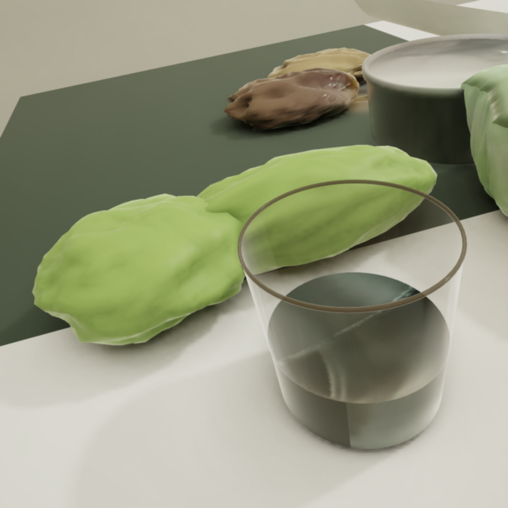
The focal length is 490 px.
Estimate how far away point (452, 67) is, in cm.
40.1
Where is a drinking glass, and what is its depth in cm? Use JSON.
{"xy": [377, 387], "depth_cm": 17.6}
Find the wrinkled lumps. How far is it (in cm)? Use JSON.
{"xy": [307, 97], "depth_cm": 48.9}
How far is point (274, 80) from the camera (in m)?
0.51
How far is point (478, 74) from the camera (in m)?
0.33
